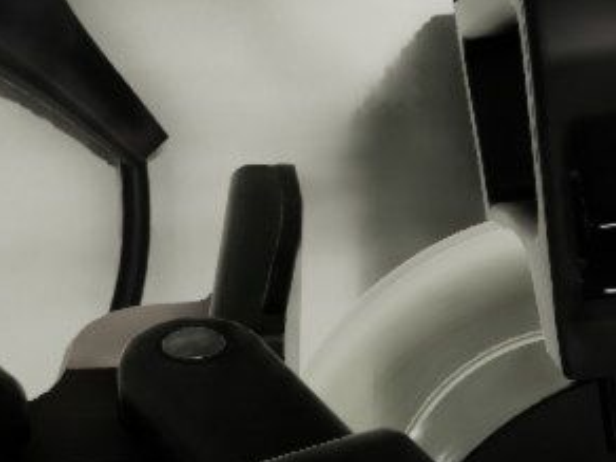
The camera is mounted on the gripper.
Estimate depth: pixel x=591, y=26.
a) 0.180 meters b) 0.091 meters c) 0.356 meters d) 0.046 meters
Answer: a) 0.180 meters
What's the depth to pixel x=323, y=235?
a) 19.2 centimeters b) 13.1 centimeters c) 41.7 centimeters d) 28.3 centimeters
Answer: d) 28.3 centimeters
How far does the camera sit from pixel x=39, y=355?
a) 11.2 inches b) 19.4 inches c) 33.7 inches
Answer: a) 11.2 inches
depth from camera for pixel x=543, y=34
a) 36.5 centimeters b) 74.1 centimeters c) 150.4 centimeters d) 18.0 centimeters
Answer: d) 18.0 centimeters
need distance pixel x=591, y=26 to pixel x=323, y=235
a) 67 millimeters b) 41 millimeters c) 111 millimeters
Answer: c) 111 millimeters
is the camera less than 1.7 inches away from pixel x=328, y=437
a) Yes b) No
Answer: b) No
